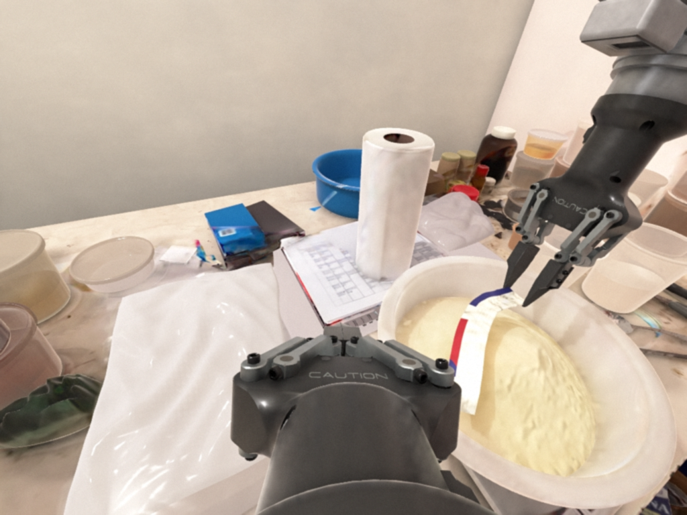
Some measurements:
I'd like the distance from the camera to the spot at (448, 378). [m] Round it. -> 0.11 m.
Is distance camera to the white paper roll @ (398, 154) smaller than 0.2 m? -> No.
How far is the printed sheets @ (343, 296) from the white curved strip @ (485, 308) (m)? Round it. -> 0.22 m.
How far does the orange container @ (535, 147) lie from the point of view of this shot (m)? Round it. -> 0.82 m.
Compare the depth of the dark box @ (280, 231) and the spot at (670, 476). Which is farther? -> The dark box @ (280, 231).
